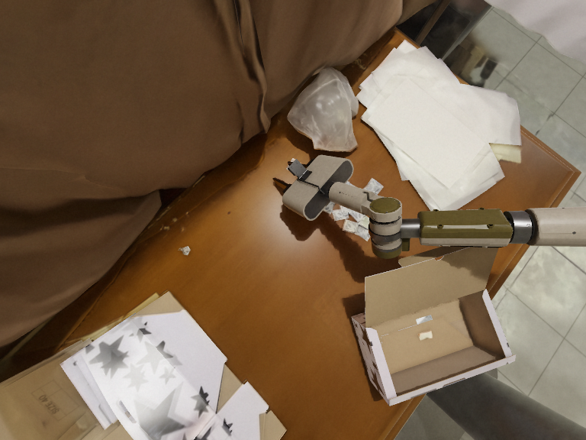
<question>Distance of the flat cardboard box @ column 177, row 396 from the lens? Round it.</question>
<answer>Roughly 19 in.</answer>
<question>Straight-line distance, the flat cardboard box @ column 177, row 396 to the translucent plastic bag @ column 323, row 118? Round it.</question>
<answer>Just about 27 in.</answer>
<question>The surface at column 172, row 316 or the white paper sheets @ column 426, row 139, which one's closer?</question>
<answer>The surface at column 172, row 316, it seems.</answer>
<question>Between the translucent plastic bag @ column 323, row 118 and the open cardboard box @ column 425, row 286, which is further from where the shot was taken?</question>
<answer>The translucent plastic bag is further away.</answer>
